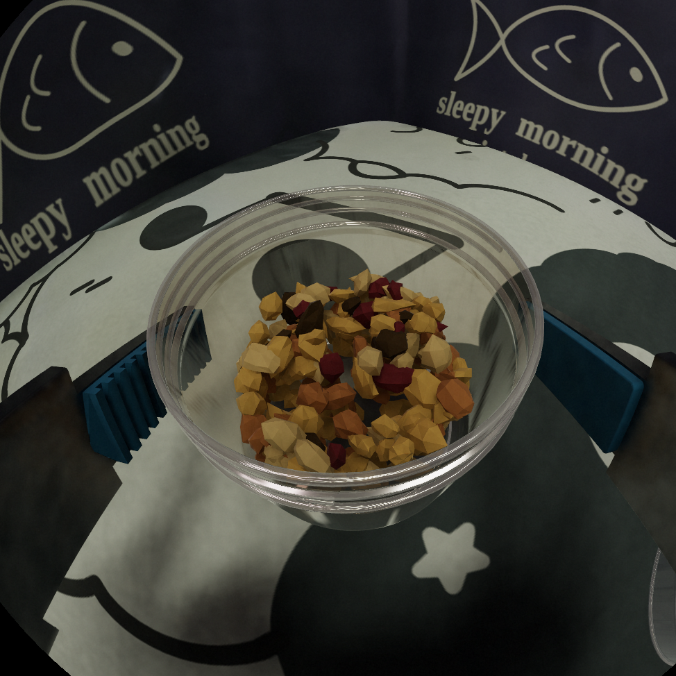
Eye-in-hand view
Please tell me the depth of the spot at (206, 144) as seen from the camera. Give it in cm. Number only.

29.2

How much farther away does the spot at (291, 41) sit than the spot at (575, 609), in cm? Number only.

20.2

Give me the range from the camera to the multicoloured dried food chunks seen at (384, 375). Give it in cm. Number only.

7.8

